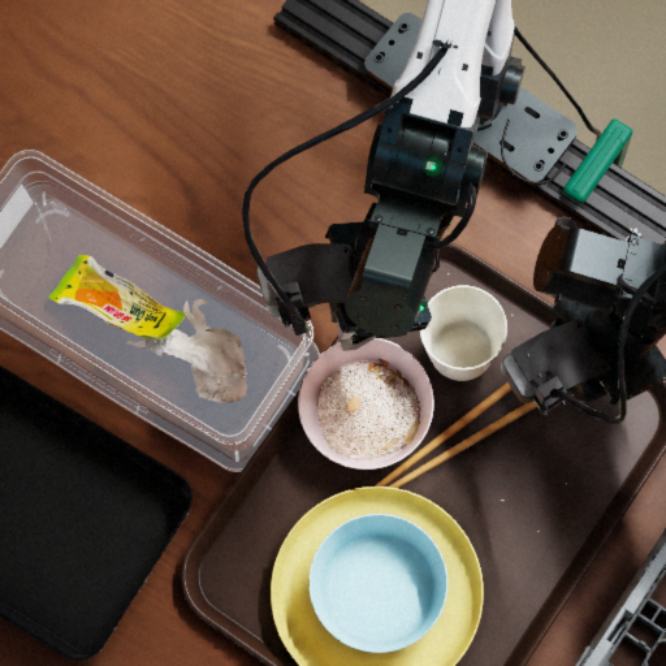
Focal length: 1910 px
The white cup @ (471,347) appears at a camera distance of 1.7 meters.
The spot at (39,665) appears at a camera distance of 1.7 meters.
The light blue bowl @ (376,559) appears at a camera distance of 1.7 meters.
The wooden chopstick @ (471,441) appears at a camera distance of 1.7 meters.
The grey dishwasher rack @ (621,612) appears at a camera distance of 1.6 meters.
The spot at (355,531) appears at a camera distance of 1.7 meters.
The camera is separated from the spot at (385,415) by 1.7 meters.
